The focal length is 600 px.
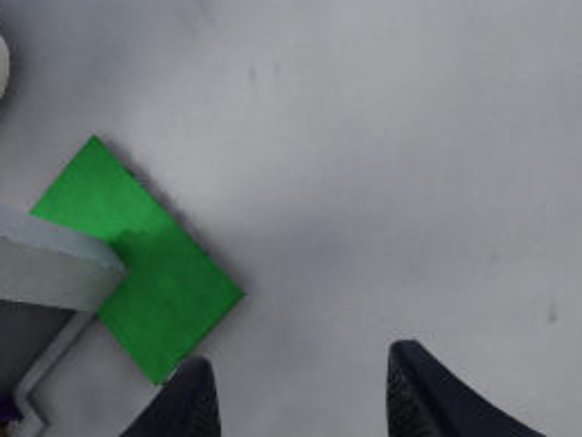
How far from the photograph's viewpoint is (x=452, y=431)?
0.081 meters

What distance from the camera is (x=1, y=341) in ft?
0.871

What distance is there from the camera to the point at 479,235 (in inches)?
10.46

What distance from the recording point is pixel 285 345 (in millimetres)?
279

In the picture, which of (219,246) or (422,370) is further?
(219,246)

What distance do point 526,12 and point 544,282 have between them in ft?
0.456

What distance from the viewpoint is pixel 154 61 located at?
1.099 feet

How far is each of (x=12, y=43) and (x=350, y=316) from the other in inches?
11.62

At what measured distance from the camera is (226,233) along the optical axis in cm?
29.9

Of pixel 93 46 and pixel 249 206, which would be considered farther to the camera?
pixel 93 46

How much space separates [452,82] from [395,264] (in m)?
0.095

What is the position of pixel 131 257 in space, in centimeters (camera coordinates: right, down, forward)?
(-8.2, 2.0, 30.1)

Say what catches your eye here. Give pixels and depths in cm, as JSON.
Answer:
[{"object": "fence", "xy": [80, 237], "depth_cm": 28.0}]

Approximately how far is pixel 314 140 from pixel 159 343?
12.7 centimetres

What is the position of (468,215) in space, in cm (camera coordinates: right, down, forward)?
(8.2, -0.2, 26.9)

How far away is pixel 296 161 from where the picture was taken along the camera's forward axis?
29.7 cm

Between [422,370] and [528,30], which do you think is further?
[528,30]

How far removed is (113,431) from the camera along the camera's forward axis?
11.50 inches
